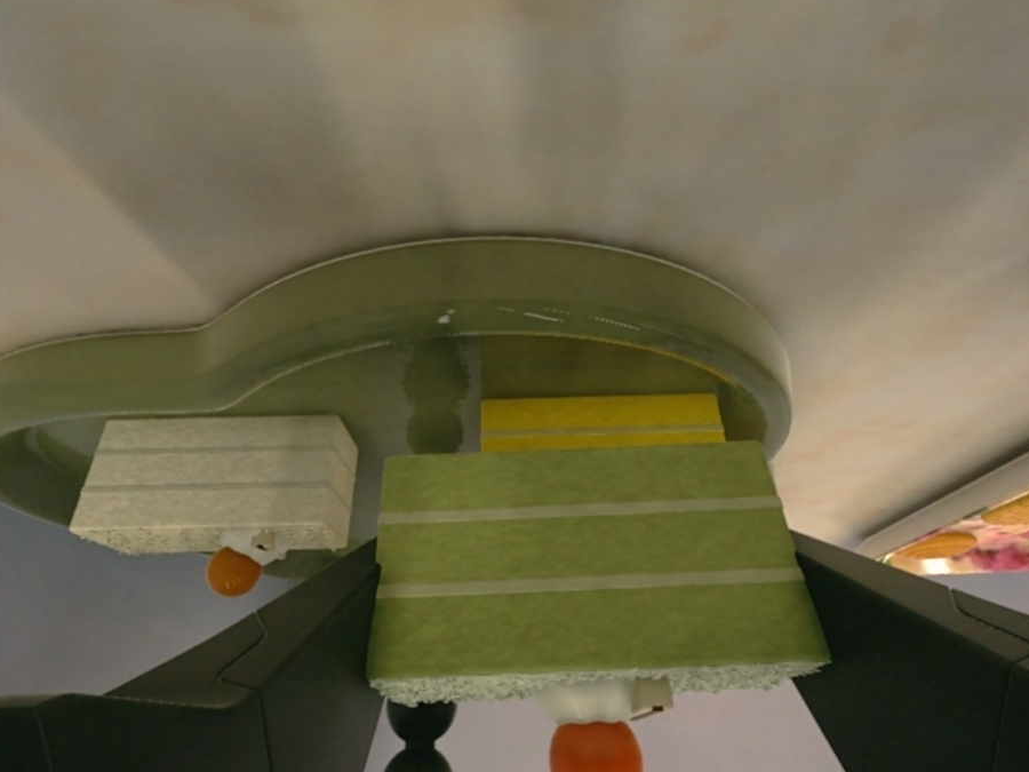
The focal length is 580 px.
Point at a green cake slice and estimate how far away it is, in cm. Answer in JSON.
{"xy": [673, 551], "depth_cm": 8.7}
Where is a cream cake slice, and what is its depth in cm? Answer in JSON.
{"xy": [226, 477], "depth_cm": 15.4}
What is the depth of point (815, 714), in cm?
8.4
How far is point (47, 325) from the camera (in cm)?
13.1
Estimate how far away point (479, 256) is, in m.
0.104
